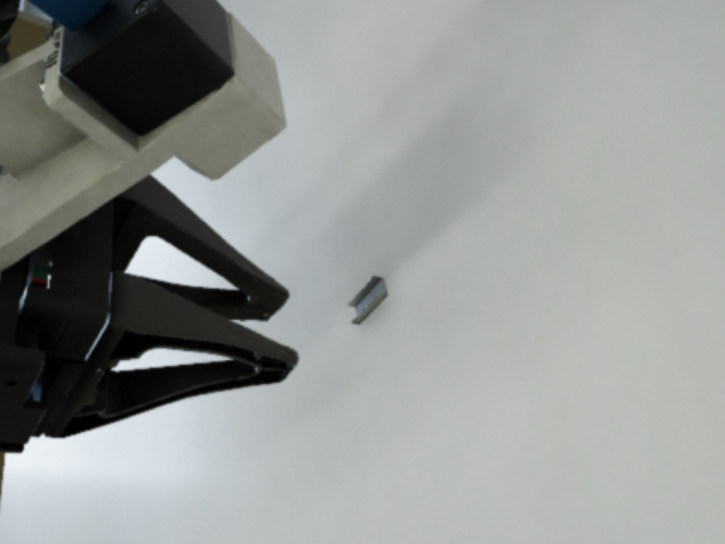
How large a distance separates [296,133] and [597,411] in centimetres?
24.4

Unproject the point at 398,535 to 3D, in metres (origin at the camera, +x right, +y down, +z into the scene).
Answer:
(0.013, 0.094, 0.277)

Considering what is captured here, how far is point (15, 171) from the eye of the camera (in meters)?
0.205

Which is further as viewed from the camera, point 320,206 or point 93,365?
point 320,206

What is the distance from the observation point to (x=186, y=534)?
42.3cm

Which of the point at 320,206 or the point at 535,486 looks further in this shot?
the point at 320,206

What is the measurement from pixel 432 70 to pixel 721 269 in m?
0.162

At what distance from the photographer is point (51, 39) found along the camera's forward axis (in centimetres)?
18.4

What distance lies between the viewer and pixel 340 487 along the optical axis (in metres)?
0.313

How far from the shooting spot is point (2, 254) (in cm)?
19.7

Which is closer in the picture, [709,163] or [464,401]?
[709,163]

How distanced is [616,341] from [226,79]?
12.6cm

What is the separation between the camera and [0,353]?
0.189 meters

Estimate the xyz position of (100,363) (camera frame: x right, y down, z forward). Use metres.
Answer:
(-0.073, 0.026, 0.222)

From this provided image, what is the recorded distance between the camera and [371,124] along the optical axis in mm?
347

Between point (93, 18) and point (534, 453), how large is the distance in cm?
16.7

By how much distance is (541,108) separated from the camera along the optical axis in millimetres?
257

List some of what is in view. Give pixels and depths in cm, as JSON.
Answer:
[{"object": "grey u-shaped channel", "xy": [366, 293], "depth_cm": 32.2}]
